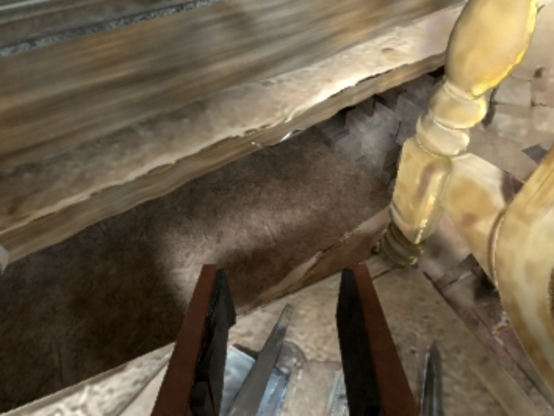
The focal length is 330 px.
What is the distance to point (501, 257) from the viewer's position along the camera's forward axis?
0.233m

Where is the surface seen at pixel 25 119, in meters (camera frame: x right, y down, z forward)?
(-0.220, -0.082, 0.284)

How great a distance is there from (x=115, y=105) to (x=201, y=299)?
0.960 feet

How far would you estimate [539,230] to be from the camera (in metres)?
0.199

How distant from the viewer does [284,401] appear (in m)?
0.297

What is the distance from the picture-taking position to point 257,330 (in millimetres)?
327

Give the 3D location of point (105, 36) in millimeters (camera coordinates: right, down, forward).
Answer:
(-151, -154, 272)

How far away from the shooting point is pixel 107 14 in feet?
0.868

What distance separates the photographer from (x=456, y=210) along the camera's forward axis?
0.252 m

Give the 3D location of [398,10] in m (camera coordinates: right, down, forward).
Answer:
(0.185, -0.308, 0.459)

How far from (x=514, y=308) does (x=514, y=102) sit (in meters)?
0.457

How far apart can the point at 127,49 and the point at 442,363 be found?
400mm

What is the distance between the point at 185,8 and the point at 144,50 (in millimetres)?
56

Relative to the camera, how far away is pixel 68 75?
0.277m

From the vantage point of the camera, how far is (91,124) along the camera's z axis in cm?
31.8

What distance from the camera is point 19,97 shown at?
10.62 inches

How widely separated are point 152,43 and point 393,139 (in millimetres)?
701
